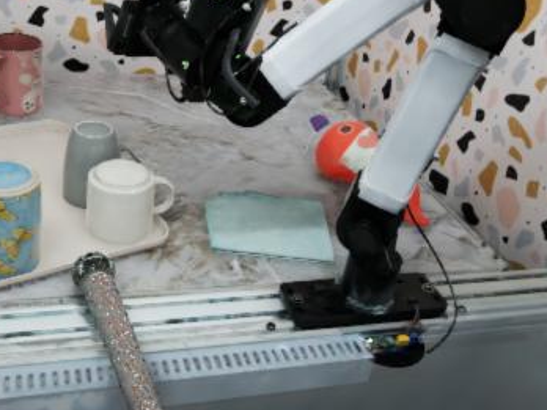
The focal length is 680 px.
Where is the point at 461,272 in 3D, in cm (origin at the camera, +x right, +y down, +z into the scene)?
(25.3, 9.1, 94.5)

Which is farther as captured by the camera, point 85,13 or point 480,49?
point 85,13

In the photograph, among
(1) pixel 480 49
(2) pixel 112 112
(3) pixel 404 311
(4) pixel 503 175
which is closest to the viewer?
(1) pixel 480 49

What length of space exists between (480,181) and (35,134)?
722 millimetres

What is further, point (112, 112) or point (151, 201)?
point (112, 112)

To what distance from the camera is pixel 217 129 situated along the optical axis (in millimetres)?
1206

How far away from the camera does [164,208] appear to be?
2.960 feet

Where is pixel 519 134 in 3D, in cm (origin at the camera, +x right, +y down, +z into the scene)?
(36.8, -10.7, 105.3)

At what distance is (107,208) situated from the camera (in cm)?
82.5

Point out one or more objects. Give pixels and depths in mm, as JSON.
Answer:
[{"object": "pink mug", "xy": [14, 73], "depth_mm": 1075}, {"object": "light teal cloth", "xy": [275, 217], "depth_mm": 960}, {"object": "glittery microphone", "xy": [134, 388], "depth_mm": 622}, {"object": "white mug", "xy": [121, 219], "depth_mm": 833}, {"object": "blue mug", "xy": [10, 187], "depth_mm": 720}]

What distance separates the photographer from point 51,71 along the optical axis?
1316 mm

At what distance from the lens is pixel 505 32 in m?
0.61

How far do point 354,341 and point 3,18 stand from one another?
937mm

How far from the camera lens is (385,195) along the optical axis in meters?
0.73

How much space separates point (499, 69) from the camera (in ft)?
3.59

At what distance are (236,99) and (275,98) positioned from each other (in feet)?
0.13

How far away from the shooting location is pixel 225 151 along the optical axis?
113.6cm

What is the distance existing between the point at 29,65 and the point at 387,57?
0.70 m
